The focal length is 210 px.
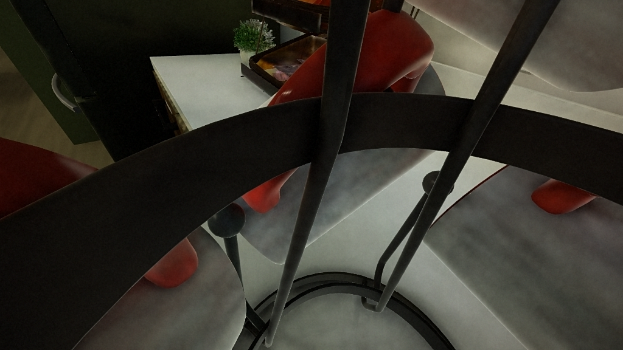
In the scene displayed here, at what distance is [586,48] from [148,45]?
3.479ft

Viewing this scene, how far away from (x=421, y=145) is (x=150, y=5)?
40.62 inches

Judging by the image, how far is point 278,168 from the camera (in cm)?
4.2

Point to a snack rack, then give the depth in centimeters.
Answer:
[306, 19], 40.3 centimeters

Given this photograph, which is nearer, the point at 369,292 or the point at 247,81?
the point at 369,292

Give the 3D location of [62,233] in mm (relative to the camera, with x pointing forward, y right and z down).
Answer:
(17, -20, 5)

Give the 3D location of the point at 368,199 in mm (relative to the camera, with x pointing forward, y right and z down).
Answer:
(111, 30, 13)

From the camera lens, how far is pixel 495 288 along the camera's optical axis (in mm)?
94

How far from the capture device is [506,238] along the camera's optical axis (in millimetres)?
88

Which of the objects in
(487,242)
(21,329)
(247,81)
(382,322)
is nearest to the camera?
(21,329)

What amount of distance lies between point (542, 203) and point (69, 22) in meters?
1.087

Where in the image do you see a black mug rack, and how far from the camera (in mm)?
(55, 298), 18 mm

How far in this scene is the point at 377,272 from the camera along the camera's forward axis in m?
0.153

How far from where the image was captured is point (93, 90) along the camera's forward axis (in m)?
0.752

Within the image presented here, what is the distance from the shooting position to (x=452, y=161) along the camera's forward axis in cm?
6.0

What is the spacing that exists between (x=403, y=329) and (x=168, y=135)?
44.37 inches

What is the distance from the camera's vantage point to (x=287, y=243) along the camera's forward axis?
0.304 ft

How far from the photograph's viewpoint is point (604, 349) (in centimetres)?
6.9

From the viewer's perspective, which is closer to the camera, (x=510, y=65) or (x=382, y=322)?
(x=510, y=65)
